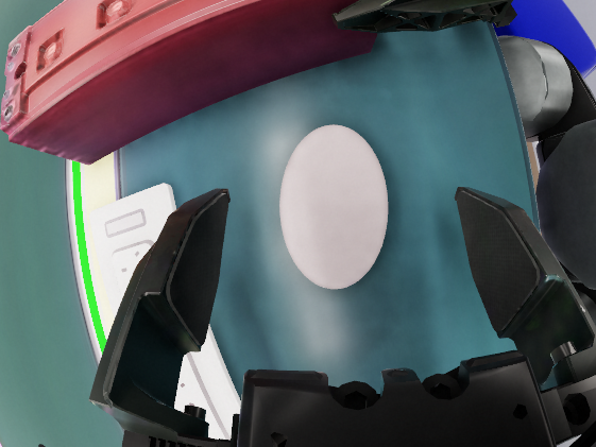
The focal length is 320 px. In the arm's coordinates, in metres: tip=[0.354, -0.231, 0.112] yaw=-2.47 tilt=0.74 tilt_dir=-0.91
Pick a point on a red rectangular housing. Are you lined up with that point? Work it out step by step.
Red rectangular housing: at (260, 18)
Spot straight below the gripper: (342, 199)
Error right in the picture ≈ -0.032 m
Error up in the picture ≈ 0.063 m
Picture right, in the arm's axes = (cos(yaw), sin(yaw)) = (cos(-2.47), sin(-2.47)) = (-0.783, -0.622)
Picture up, in the arm's axes = (-sin(yaw), cos(yaw)) = (0.622, -0.783)
Move = error right · picture right + error up · picture up = -0.032 · (-0.783, -0.622) + 0.063 · (0.622, -0.783) = (0.064, -0.029) m
Target = tip + move = (0.354, -0.231) + (0.064, -0.029) = (0.418, -0.260) m
Length of the move = √(0.064² + (-0.029)²) = 0.070 m
Lined up (within 0.02 m)? 0.070 ≥ 0.02, so no
